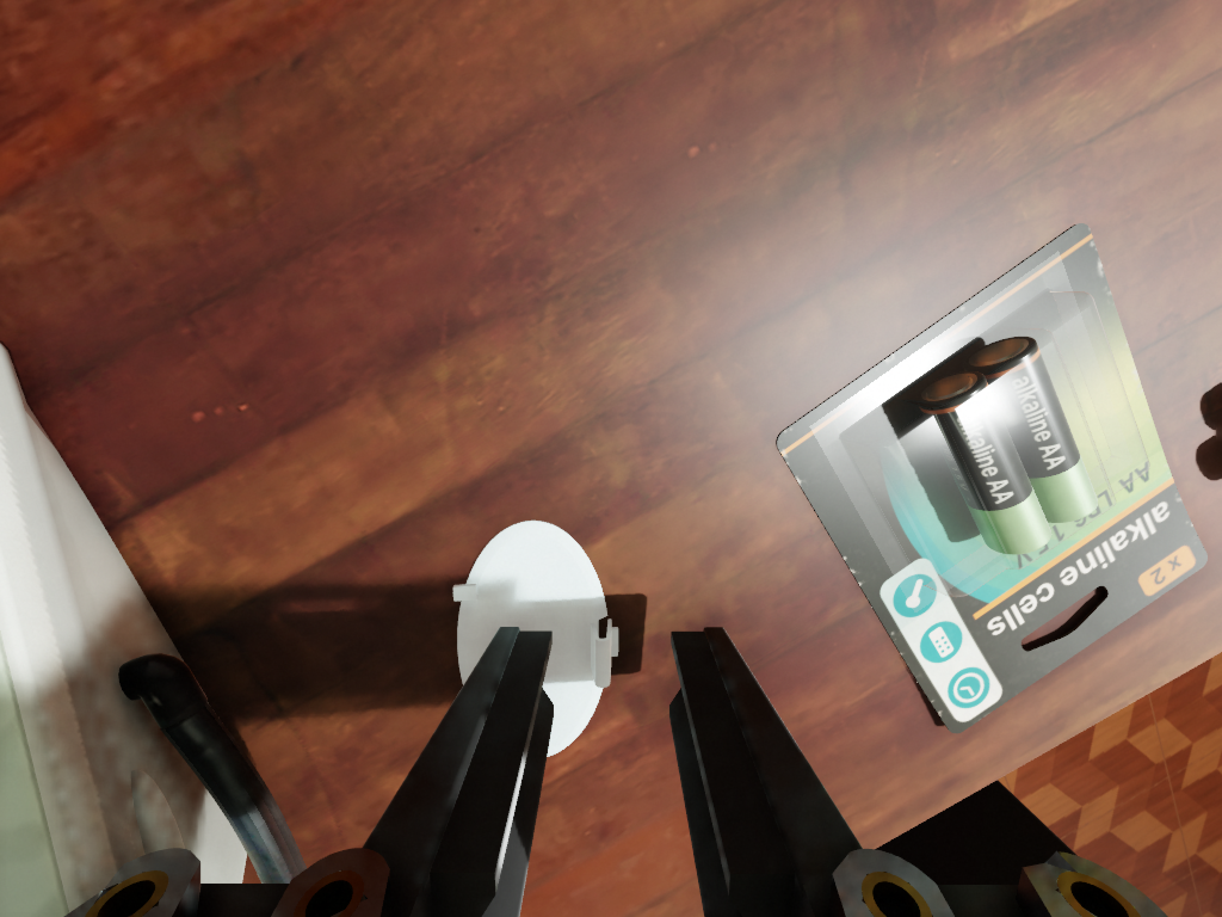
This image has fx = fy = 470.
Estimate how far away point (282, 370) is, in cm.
10.0
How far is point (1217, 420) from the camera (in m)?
0.136
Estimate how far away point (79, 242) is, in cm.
9.0
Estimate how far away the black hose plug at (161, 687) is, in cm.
8.9
